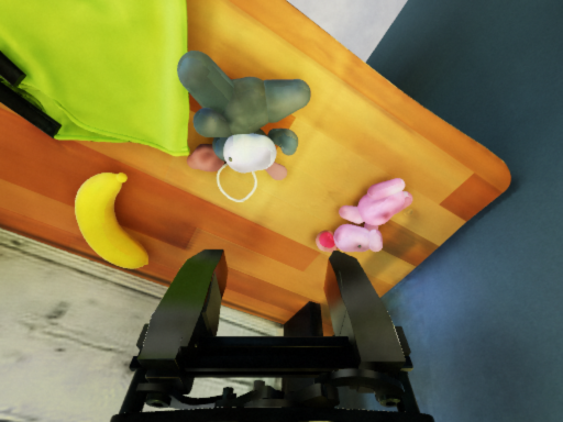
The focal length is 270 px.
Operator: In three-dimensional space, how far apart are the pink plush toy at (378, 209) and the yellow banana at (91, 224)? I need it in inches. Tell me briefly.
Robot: Roughly 8.0 in in a straight line.
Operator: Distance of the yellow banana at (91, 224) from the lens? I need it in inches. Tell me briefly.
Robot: Estimated at 7.6 in.
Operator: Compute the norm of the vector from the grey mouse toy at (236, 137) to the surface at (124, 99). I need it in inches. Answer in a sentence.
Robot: My estimate is 2.8 in.
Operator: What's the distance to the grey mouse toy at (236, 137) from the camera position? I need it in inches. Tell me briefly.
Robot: 6.0 in.
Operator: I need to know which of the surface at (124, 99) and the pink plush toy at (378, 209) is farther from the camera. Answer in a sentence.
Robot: The pink plush toy at (378, 209) is more distant.
